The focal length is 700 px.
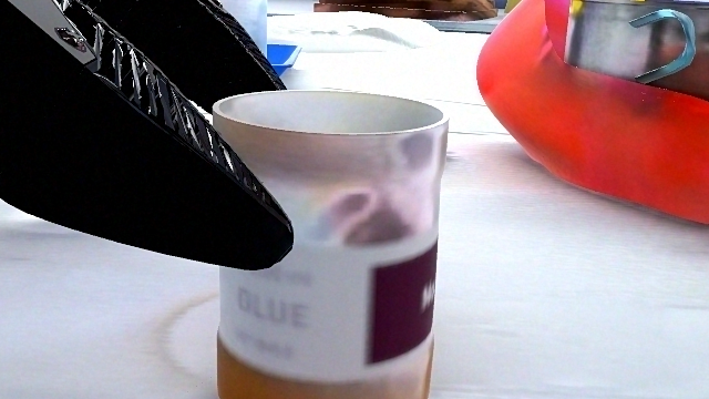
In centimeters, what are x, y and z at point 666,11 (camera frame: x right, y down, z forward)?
(16.3, -9.8, 36.5)

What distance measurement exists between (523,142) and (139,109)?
16.50 inches

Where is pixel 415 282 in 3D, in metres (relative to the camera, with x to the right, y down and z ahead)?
(0.015, 0.021, 0.176)

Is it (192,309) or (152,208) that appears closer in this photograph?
(152,208)

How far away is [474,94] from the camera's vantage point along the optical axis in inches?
31.02

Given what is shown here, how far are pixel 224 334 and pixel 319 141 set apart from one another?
0.215 ft

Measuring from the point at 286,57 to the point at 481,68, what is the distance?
17.35 inches

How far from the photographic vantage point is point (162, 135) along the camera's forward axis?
4.50 inches

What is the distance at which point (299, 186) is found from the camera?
15.7cm

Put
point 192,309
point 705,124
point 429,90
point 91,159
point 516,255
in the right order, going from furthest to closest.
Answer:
point 429,90 > point 705,124 > point 516,255 > point 192,309 > point 91,159

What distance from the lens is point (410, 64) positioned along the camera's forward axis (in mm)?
1004

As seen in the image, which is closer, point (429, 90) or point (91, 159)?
point (91, 159)

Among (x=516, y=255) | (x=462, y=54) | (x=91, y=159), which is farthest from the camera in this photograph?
(x=462, y=54)

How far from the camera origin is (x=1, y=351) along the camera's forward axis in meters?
0.23

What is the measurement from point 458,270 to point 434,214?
5.31 inches

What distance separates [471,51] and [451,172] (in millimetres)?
738

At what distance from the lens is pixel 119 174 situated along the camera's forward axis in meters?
0.12

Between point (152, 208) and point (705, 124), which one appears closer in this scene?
point (152, 208)

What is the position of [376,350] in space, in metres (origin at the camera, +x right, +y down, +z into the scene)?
(0.005, 0.038, 0.174)

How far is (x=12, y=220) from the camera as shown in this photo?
0.34 m

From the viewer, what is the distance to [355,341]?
0.17 metres

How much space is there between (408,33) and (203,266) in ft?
3.05

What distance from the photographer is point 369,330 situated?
171mm
